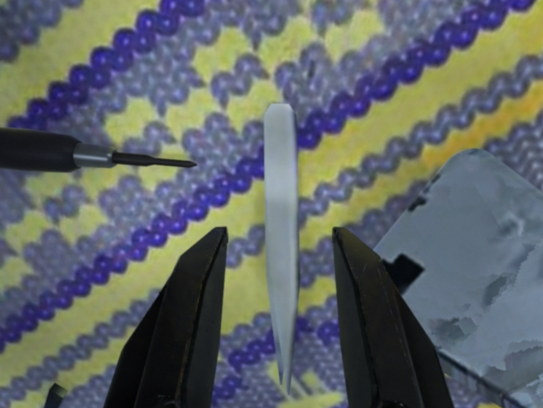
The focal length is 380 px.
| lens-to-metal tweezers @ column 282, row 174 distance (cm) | 13 |
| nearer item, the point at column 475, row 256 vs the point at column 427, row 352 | point at column 427, row 352 |
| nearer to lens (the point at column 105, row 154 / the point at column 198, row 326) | point at column 198, row 326 |
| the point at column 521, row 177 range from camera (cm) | 13 |
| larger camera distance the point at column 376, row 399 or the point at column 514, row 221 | point at column 514, row 221 |
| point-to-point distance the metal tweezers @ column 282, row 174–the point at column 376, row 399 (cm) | 8 |
